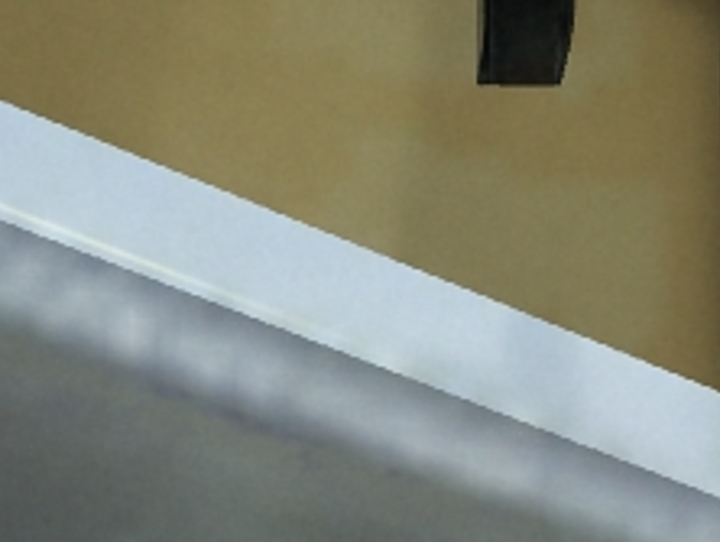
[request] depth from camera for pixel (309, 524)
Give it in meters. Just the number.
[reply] 0.22
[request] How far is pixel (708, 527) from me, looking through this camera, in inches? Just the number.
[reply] 8
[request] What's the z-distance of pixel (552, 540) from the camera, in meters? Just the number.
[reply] 0.21
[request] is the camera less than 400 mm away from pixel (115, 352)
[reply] yes
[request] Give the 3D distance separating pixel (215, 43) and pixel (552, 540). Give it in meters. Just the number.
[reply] 0.22
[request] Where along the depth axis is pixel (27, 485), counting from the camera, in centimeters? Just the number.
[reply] 22
